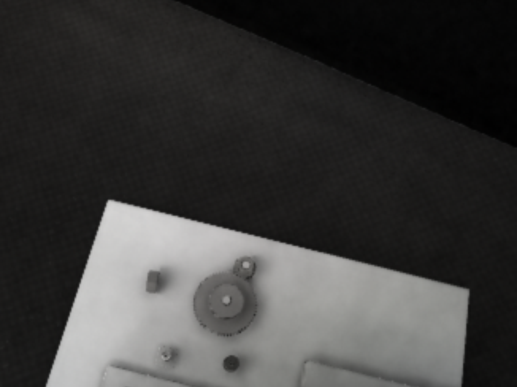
Would the large grey gear @ [221, 324] make it through a 4 in-wide passage? Write 1 for yes and 0 for no.
1
What's the camera's distance to the large grey gear @ [221, 324]? I need it in inches. Digits only.
21.6
